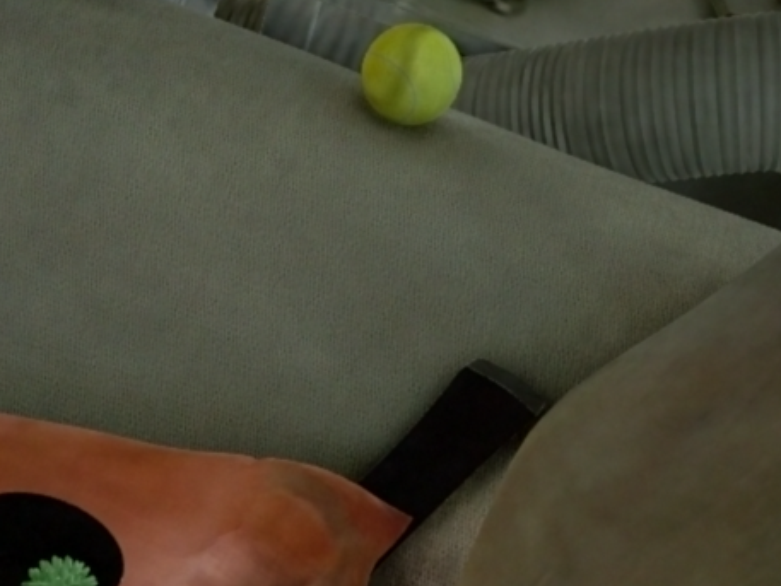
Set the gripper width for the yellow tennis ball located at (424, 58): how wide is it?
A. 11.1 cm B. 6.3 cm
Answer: B.
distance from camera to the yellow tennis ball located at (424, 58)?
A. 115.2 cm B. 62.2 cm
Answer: A.
